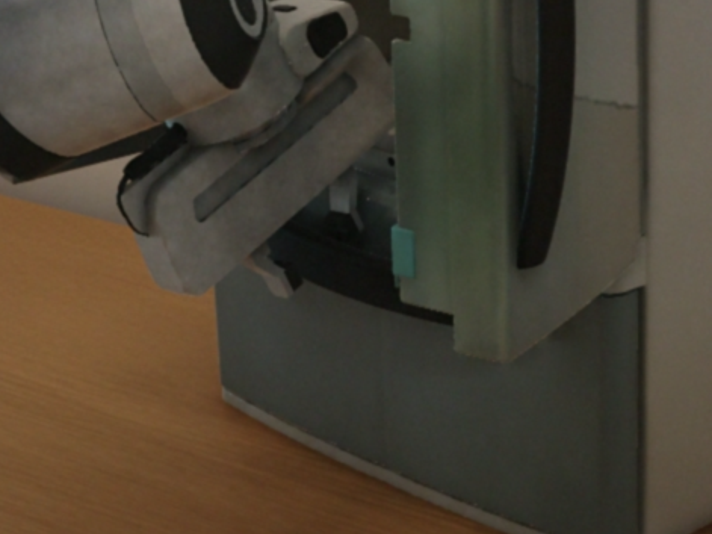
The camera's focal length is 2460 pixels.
Input: What's the camera depth reading for the surface at <236, 111>? No need to be exact.
Output: roughly 1.4 metres
Input: camera to the surface at <44, 105> longer than camera to the surface at <375, 457>? True or false?
Output: false
Input: What's the camera's distance to the surface at <200, 445>? No need to be exact.
Output: roughly 1.7 metres
Input: Is the surface at <201, 498> more distant from the camera than 4 metres? True or false?
Output: false
Input: What is the distance between the camera and the surface at <600, 353>? No need to be exact.
Output: roughly 1.5 metres
